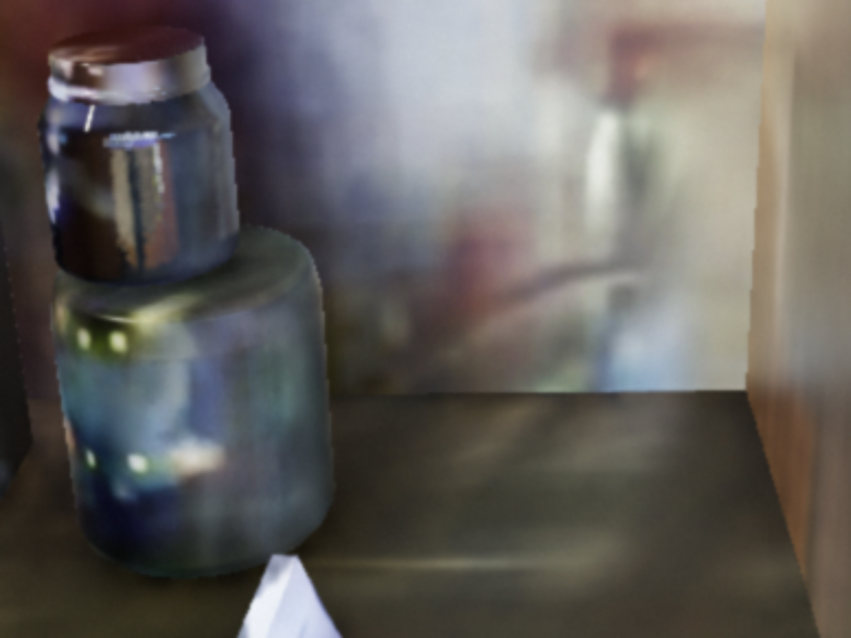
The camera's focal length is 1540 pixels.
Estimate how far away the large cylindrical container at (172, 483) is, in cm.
54.3
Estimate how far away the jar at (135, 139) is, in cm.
54.7
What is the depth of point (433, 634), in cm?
50.7
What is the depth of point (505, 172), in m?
0.629
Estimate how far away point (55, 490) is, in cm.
59.7
